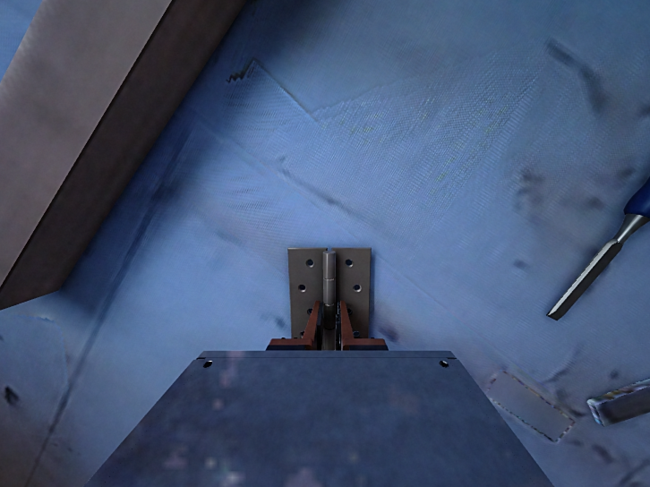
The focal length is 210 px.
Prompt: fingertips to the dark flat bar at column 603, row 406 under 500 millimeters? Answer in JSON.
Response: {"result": true}

